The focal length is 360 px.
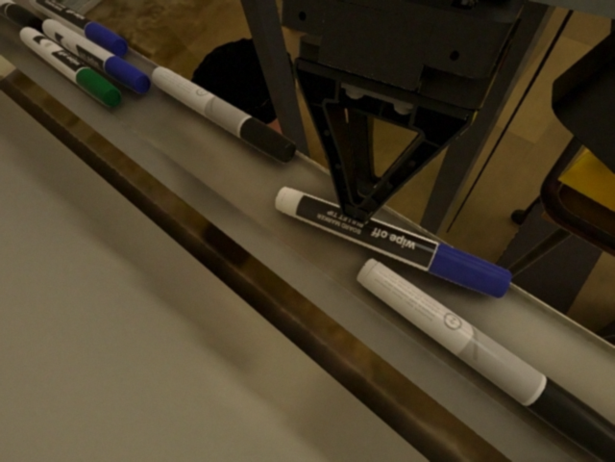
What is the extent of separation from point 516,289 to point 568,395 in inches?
2.14

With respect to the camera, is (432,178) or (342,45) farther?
(432,178)

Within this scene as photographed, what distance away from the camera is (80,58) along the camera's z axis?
0.33 metres

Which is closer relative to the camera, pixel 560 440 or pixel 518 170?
pixel 560 440

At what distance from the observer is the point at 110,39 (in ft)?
1.01

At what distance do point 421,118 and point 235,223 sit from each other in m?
0.14

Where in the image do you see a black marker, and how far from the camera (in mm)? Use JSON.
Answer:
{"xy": [382, 279], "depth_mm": 195}

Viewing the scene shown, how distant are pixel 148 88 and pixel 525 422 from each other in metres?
0.34

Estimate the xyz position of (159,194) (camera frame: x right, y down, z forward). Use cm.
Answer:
(-50.9, -12.4, 124.3)

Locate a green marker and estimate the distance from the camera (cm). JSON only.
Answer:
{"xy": [66, 68], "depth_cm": 30.1}

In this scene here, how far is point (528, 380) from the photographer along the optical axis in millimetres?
167

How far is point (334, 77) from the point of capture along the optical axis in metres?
0.13

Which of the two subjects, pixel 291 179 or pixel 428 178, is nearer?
pixel 291 179

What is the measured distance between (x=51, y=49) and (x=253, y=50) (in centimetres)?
86.0

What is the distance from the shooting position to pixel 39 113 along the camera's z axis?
58.57 inches

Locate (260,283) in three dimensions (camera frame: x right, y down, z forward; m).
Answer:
(-0.138, 0.155, 1.067)

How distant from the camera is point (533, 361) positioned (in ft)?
0.61

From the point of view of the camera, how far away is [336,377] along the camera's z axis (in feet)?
3.08

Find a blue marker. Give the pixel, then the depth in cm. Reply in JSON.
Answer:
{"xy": [351, 229], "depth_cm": 21.0}

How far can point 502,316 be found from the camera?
19.5 cm
